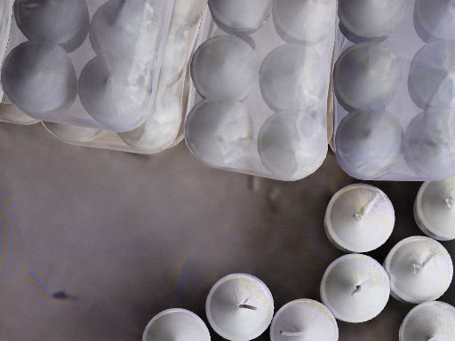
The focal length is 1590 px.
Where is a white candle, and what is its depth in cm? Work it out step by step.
Pixel: (239, 314)
Edges: (205, 307), (273, 307)
Apparent size = 273 - 205 = 68 px
Actual size ≈ 3.8 cm
Depth = focal length · actual size / apparent size = 1590 · 3.8 / 68 = 88.9 cm
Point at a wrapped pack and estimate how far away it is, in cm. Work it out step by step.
Pixel: (279, 60)
Edges: (189, 82), (327, 91)
Apparent size = √((327 - 189)² + (91 - 82)²) = 138 px
Actual size ≈ 7.5 cm
Depth = focal length · actual size / apparent size = 1590 · 7.5 / 138 = 86.4 cm
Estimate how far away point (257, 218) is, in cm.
92.5
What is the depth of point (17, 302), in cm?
91.9
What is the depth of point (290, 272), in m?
0.921
